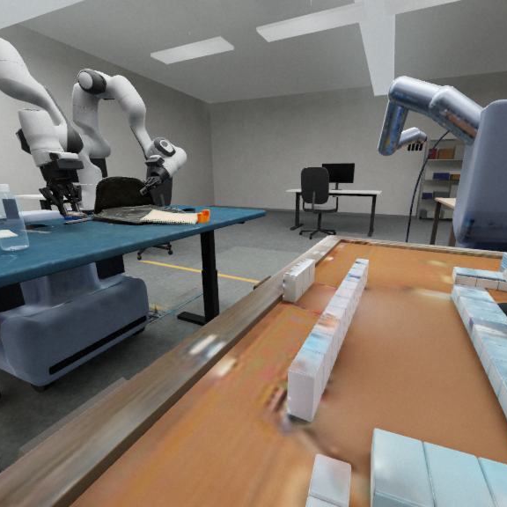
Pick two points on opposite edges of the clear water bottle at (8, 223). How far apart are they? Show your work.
Actual size ≈ 14.4 cm
Endpoints: (1, 191), (15, 249)
Size in pixels = √((15 - 1)² + (249 - 191)²) = 60 px
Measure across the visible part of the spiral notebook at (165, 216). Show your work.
Actual size ≈ 20.2 cm
Endpoints: (147, 215), (197, 218)
Size in pixels = √((197 - 147)² + (218 - 215)²) = 50 px
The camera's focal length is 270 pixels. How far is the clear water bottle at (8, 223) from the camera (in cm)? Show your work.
Distance from the camera = focal length × actual size / size in pixels = 270 × 14.4 / 60 = 64.8 cm
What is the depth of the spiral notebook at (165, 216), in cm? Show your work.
Distance from the camera = focal length × actual size / size in pixels = 270 × 20.2 / 50 = 109.1 cm
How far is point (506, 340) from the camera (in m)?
0.31
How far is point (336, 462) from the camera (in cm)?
17.6
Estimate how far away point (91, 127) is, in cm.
140.2
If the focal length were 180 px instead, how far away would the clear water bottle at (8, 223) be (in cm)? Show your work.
Distance from the camera = focal length × actual size / size in pixels = 180 × 14.4 / 60 = 43.2 cm
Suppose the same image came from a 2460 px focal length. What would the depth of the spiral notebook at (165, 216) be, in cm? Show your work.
Distance from the camera = focal length × actual size / size in pixels = 2460 × 20.2 / 50 = 993.8 cm
